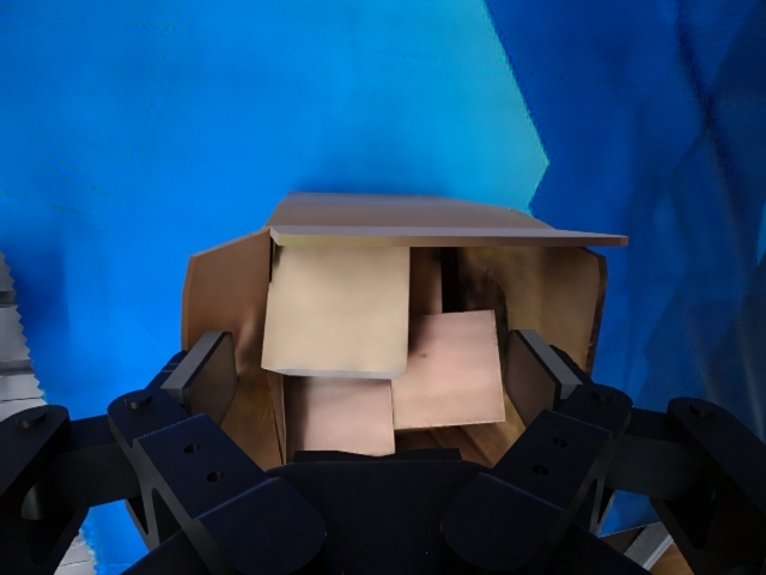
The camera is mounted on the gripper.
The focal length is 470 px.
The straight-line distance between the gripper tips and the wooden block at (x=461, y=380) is 2.7 inches.
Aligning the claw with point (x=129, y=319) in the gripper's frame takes 5.4 inches left and 1.3 inches down.
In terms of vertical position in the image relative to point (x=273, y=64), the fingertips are further down.
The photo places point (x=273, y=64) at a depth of 10.1 inches.
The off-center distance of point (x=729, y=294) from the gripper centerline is 12.6 inches right.
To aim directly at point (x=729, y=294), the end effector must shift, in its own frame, down.
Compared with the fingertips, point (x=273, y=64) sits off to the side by 2.0 inches left.
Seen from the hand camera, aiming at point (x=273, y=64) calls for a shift up.
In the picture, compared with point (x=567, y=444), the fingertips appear higher.
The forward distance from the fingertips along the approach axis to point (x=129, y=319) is 4.6 inches.
